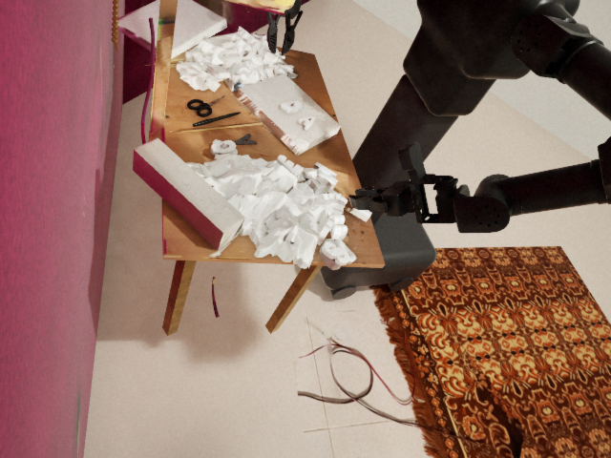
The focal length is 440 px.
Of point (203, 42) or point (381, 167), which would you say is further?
point (381, 167)

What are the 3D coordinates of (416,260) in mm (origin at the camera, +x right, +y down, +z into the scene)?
(428, 123, 1674)

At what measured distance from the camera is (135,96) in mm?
2010

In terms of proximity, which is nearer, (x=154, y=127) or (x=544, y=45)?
(x=544, y=45)

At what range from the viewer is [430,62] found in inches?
44.92

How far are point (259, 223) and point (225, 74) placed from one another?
19.68 inches

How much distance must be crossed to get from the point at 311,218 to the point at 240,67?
1.814ft

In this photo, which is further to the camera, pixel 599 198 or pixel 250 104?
pixel 250 104

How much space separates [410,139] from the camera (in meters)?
1.265

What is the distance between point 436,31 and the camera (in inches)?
42.71

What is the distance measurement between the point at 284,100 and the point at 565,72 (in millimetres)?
687

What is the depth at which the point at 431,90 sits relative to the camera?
1145 mm

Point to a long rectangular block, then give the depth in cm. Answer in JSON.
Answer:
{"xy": [168, 186], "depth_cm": 89.0}

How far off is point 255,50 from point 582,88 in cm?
85.0

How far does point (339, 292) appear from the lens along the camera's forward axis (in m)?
1.650

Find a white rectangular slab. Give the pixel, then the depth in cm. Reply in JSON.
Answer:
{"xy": [268, 98], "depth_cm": 121.2}

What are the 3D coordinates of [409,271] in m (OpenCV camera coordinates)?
(0.409, 0.168, 1.717)

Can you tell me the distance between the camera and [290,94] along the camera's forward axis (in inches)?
49.48

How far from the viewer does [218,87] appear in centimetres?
120.5
